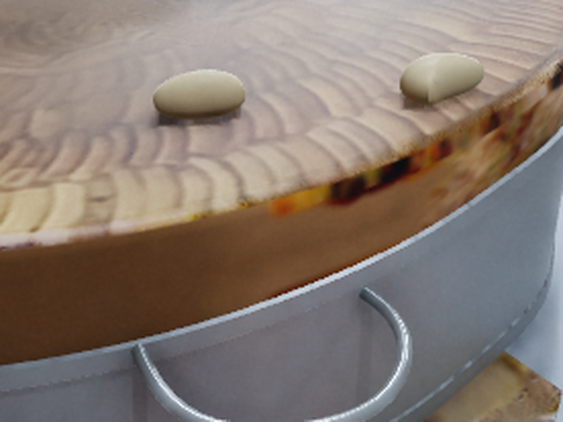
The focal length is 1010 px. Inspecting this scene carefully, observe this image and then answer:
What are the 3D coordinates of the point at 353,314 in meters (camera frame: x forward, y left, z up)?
(0.327, -0.024, -0.034)

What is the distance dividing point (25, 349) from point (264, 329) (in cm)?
7.1

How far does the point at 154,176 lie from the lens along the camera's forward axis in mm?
298

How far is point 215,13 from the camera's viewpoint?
427 mm

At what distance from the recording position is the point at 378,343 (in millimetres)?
342

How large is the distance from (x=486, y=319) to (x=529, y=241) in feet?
0.12

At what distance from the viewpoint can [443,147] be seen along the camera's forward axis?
32.0 cm

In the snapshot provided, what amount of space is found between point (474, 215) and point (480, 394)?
8.5 cm

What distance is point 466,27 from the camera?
15.67 inches

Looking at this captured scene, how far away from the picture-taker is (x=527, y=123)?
1.164 ft

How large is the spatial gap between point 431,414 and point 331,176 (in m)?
0.13

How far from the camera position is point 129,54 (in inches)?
15.40

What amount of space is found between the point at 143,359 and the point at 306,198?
66 mm

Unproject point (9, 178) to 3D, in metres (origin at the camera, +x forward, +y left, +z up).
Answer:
(0.301, 0.080, 0.010)

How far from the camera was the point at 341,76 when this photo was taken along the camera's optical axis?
361 mm

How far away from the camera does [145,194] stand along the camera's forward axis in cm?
28.8

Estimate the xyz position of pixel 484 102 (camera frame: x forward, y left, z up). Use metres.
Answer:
(0.336, -0.068, 0.036)

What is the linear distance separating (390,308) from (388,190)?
0.04 metres
